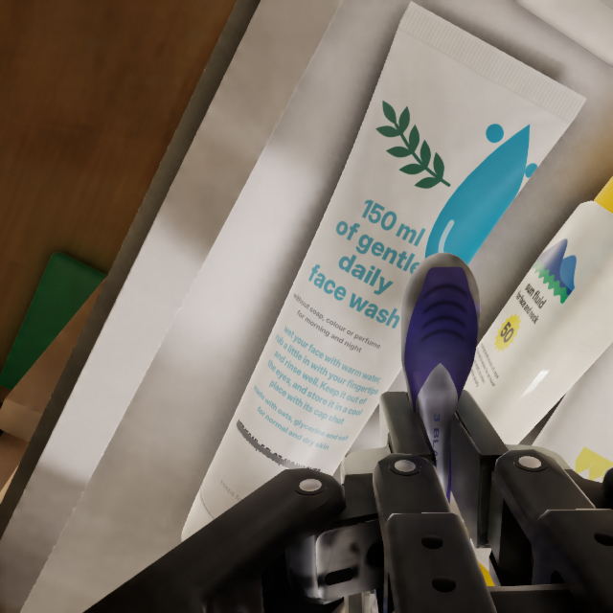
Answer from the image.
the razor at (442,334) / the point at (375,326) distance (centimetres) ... 5.4
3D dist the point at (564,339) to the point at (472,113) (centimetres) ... 7.1
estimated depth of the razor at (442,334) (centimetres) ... 14.2
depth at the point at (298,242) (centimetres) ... 21.6
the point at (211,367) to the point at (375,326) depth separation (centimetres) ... 3.8
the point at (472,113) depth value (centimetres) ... 18.7
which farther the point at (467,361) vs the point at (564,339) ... point at (564,339)
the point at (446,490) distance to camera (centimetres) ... 15.5
